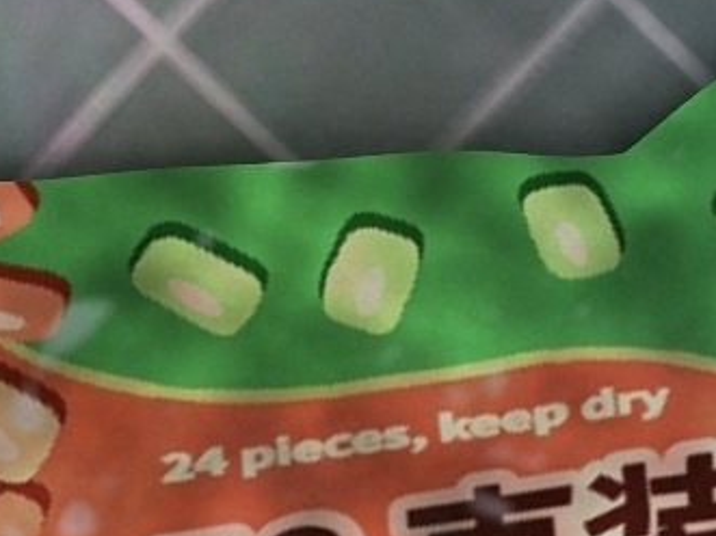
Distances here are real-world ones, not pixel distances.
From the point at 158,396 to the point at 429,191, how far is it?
44mm

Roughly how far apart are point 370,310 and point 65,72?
55mm

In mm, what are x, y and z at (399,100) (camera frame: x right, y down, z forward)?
(6, -23, 215)

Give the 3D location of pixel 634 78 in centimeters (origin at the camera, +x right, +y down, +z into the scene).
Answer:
(3.8, -2.6, 21.7)

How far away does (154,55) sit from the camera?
21.1 cm

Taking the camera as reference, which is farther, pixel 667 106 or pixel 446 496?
pixel 667 106

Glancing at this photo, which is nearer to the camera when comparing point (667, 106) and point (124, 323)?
point (124, 323)

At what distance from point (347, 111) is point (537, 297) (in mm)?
39

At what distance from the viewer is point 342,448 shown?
0.628 feet

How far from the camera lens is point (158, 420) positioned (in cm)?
19.0

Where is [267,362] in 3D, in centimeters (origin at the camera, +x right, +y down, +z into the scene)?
(-1.1, 1.2, 19.2)

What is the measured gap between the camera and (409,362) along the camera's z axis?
0.193 m

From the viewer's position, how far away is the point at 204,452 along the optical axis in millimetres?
190

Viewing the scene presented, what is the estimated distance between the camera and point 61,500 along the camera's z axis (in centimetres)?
18.8

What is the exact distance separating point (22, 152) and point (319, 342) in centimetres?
5.2

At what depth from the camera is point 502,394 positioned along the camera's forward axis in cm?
19.4

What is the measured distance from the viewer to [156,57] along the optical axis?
0.693 ft

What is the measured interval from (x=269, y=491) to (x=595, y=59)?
0.076 m

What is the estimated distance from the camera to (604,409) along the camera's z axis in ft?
0.636

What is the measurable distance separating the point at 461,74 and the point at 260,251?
40 millimetres

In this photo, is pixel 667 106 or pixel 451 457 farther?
pixel 667 106
